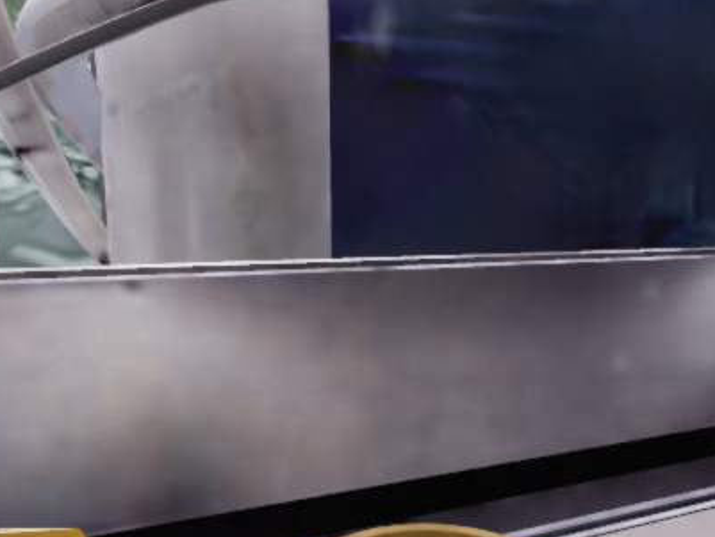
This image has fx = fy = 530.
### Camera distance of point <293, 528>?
around 164 millimeters

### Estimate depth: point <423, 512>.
around 178 millimeters

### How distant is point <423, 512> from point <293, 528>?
around 45 millimeters

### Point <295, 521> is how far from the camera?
around 164 millimeters

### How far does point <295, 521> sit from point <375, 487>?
around 28 millimeters

